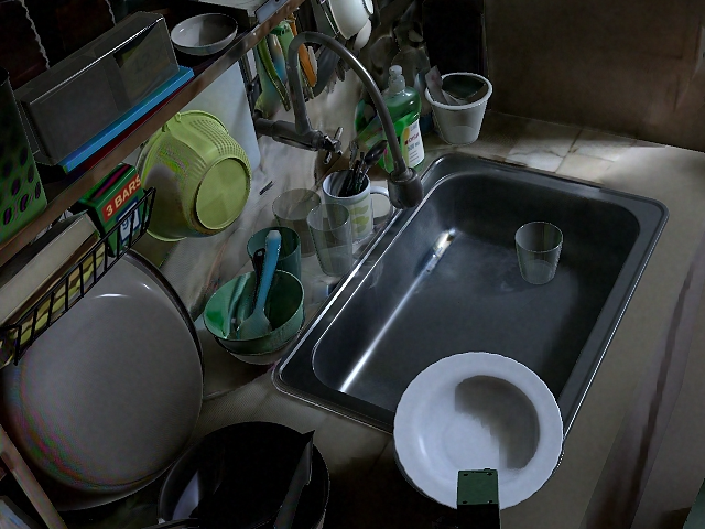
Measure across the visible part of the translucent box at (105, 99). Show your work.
Physical size ≈ 9.0 cm
Edge pixels: (75, 52), (125, 130)
Size in the image = √((125 - 75)² + (130 - 52)²) = 93 px
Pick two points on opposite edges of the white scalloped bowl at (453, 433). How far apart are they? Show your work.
Physical size ≈ 20.5 cm
Edge pixels: (393, 429), (562, 433)
Size in the image = √((562 - 393)² + (433 - 429)²) = 169 px
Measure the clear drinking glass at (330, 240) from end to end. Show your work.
Physical size ≈ 12.3 cm
Edge pixels: (326, 202), (334, 276)
Size in the image = √((334 - 326)² + (276 - 202)²) = 74 px
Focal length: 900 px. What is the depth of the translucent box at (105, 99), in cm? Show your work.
Depth = focal length · physical size / size in the image = 900 · 9.0 / 93 = 87.1 cm
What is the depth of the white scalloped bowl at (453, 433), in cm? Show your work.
Depth = focal length · physical size / size in the image = 900 · 20.5 / 169 = 109.2 cm
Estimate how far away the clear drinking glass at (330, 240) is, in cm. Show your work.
Depth = focal length · physical size / size in the image = 900 · 12.3 / 74 = 149.6 cm
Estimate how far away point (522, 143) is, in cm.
170.5
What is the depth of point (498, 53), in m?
1.700
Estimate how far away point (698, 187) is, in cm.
155.5
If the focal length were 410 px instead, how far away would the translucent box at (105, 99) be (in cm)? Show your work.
Depth = focal length · physical size / size in the image = 410 · 9.0 / 93 = 39.7 cm
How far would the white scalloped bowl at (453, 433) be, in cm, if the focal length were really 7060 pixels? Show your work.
Depth = focal length · physical size / size in the image = 7060 · 20.5 / 169 = 856.4 cm
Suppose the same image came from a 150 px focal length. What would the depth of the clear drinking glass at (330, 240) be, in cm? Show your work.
Depth = focal length · physical size / size in the image = 150 · 12.3 / 74 = 24.9 cm
